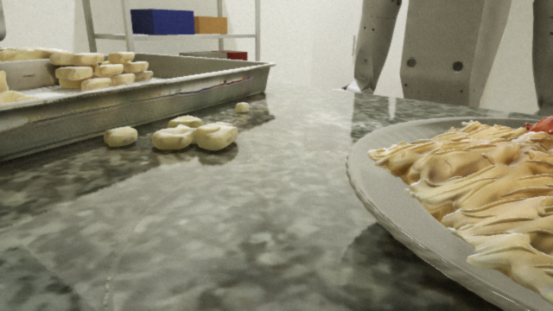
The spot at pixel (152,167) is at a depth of 24.0 centimeters.
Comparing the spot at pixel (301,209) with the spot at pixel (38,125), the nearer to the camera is the spot at pixel (301,209).
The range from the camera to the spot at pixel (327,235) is 16.5 centimeters.
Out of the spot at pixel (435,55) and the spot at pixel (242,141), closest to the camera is the spot at pixel (242,141).
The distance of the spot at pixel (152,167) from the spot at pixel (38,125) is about 9.1 centimeters.
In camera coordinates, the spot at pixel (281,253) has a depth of 15.1 centimeters.
